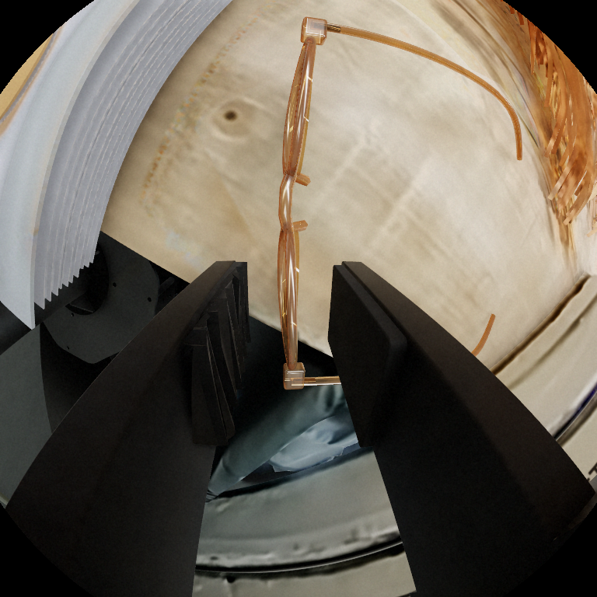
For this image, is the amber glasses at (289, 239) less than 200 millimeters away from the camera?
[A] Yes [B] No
A
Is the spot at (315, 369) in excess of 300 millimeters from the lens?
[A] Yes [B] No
B
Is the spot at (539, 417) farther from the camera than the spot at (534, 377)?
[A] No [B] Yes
A
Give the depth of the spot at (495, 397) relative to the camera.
20 millimeters
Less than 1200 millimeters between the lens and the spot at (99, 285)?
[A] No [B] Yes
B
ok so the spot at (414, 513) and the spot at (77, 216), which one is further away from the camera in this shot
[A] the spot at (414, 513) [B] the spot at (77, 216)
B
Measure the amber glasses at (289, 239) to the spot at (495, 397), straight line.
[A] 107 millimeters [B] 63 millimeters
B
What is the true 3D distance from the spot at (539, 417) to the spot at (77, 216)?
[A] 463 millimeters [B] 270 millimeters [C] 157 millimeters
B
